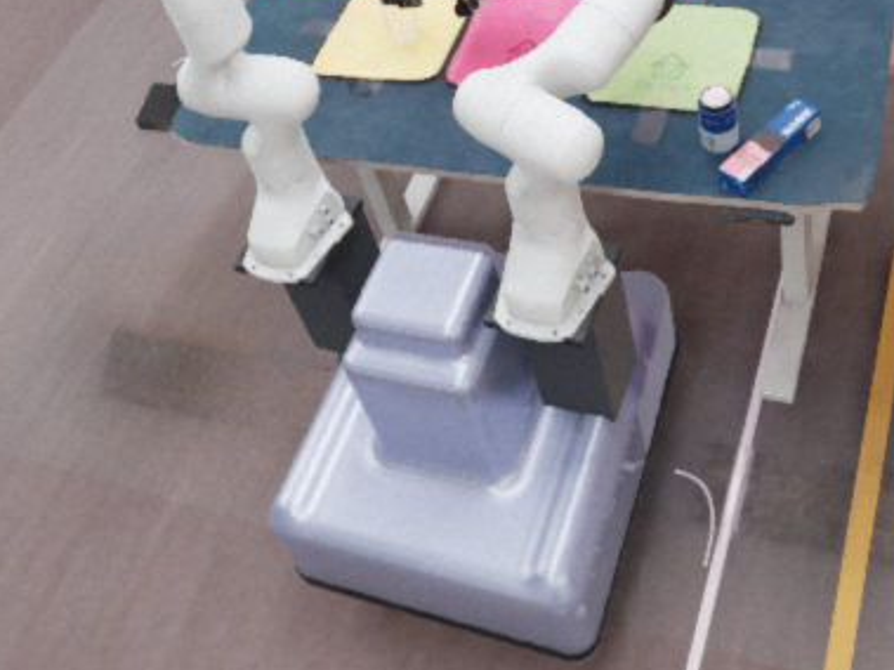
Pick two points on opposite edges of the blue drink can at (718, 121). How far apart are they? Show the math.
True span: about 12.0 cm
Edges: (718, 85), (718, 152)
Span in pixels = 152 - 85 = 67 px
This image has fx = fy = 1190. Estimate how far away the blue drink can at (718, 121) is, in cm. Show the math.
Depth = focal length * true span / span in pixels = 1190 * 12.0 / 67 = 213.1 cm
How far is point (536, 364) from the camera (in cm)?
212.6
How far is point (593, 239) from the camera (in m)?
1.902
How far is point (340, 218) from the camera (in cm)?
217.9
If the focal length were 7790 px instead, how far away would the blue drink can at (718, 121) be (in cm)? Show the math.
Depth = focal length * true span / span in pixels = 7790 * 12.0 / 67 = 1395.2 cm
